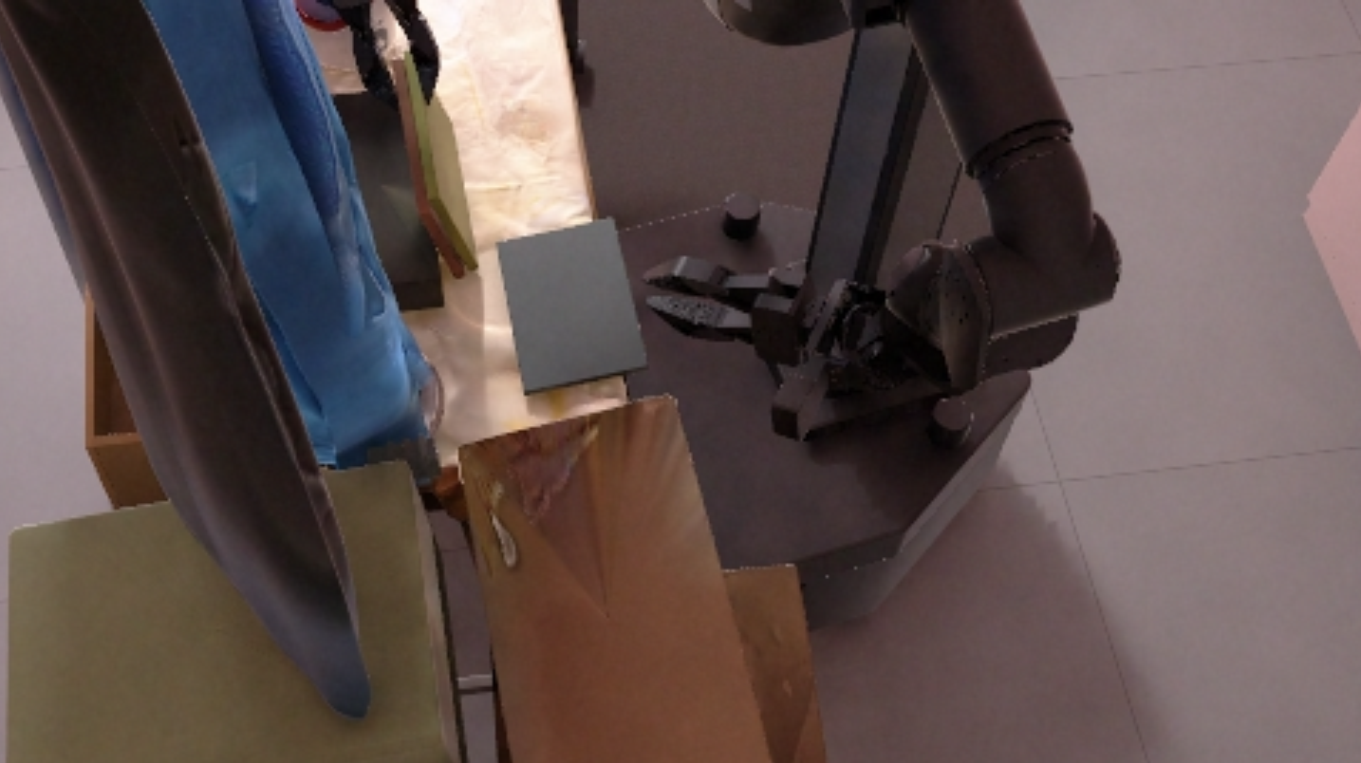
width across the book near (596, 340): 0.13 m.
point-to-point distance the book near (596, 340)–the green book near (445, 169): 0.24 m.
the green book near (445, 169) distance from viewpoint: 1.79 m.
